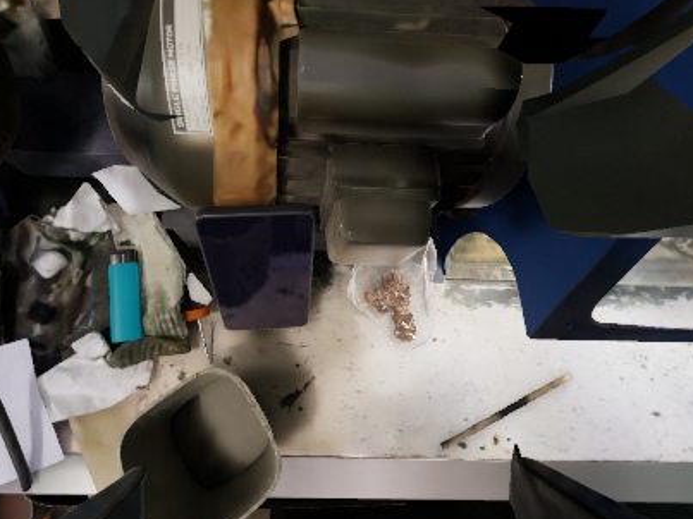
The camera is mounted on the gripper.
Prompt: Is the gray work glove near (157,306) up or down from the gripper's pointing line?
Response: Down

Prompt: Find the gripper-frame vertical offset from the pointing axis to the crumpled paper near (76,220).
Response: 28 millimetres up

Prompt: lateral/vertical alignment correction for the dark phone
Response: 35 millimetres to the left, then 7 millimetres up

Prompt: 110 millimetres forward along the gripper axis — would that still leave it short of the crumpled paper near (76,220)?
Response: Yes

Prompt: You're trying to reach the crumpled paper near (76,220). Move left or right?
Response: Left

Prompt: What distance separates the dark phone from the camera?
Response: 280 millimetres

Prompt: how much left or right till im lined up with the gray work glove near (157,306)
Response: 140 millimetres to the left

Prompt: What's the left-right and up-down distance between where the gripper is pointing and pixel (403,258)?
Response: 58 millimetres to the right, then 18 millimetres up

